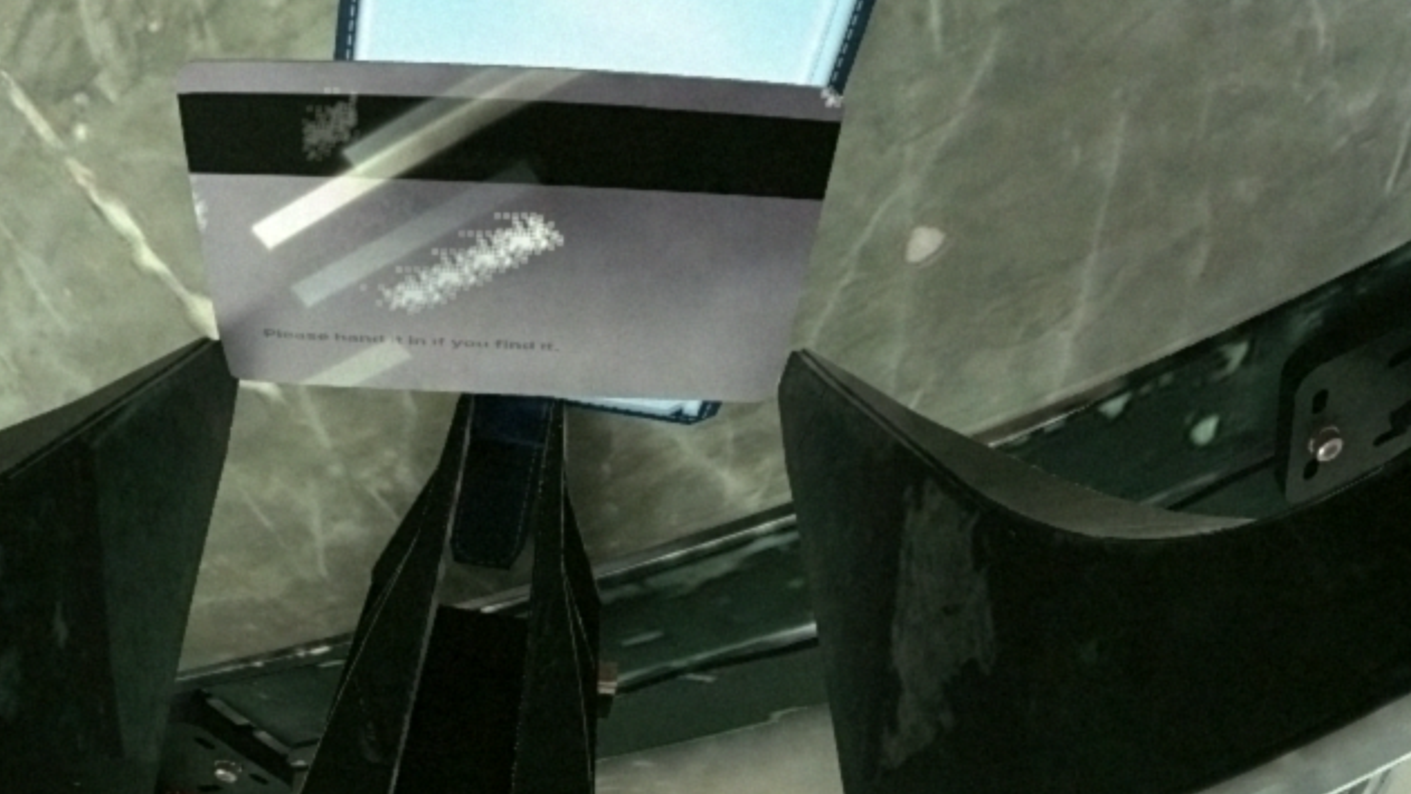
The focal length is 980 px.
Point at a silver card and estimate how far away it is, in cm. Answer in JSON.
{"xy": [566, 267], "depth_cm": 13.5}
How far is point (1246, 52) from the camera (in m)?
0.189
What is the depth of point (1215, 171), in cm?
20.9
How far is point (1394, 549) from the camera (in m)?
0.034
